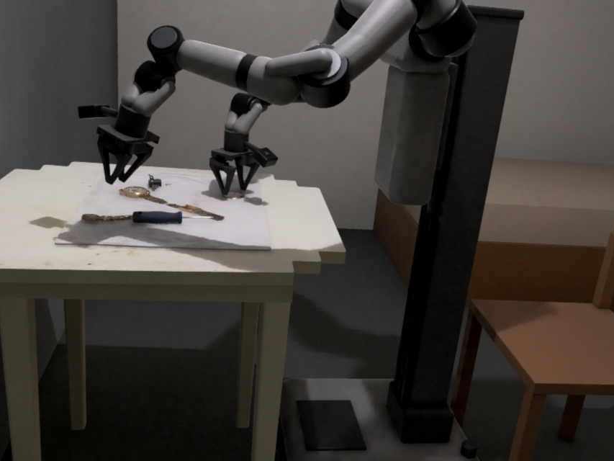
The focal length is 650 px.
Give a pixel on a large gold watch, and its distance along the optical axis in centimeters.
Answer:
(140, 194), 145.5 centimeters

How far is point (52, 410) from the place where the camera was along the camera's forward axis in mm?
1917

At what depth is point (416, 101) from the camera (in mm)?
1315

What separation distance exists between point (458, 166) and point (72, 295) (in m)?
0.826

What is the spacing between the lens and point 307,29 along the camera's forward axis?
329.5 centimetres

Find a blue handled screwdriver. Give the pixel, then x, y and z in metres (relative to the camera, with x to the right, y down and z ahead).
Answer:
(146, 215), at (-0.320, -0.029, 1.295)

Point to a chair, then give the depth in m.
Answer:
[569,354], 1.587 m

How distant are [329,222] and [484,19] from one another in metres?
0.521

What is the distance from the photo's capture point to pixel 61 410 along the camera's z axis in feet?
6.301

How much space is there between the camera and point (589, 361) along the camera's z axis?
5.126ft

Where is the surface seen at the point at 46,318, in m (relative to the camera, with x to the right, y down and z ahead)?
(-0.843, 0.285, 2.102)

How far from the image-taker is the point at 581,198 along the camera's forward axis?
292.4 cm

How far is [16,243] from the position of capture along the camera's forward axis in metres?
1.166

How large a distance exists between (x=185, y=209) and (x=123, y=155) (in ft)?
0.927

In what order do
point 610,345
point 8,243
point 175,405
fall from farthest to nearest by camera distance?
point 175,405 → point 610,345 → point 8,243

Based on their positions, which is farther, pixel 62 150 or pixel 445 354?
pixel 62 150

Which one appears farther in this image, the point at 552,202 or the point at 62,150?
the point at 552,202

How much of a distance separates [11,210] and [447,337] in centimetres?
101.0

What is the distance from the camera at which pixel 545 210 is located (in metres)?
2.759

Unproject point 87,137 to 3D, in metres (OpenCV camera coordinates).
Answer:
(-0.881, -0.371, 2.608)
